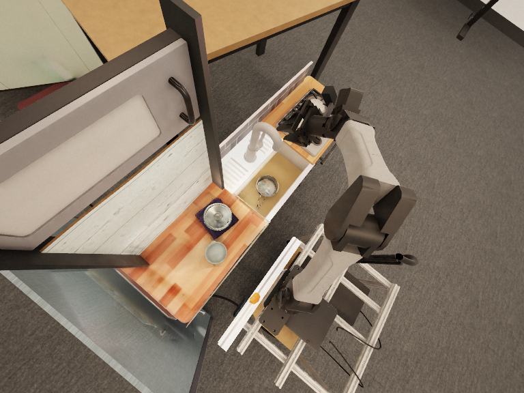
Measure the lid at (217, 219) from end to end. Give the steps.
Real size ≈ 9.3 cm
Edge pixels: (217, 202), (217, 230)
Size in the image = 230 - 202 = 28 px
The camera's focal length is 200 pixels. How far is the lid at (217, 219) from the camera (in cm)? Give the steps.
Distance from the camera = focal length × real size / size in the image = 200 × 9.3 / 28 = 66.4 cm
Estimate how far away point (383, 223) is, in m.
0.312
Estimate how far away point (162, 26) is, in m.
0.623
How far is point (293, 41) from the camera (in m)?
1.759
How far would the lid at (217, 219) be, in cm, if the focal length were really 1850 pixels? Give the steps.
Distance from the camera = focal length × real size / size in the image = 1850 × 9.3 / 28 = 614.5 cm
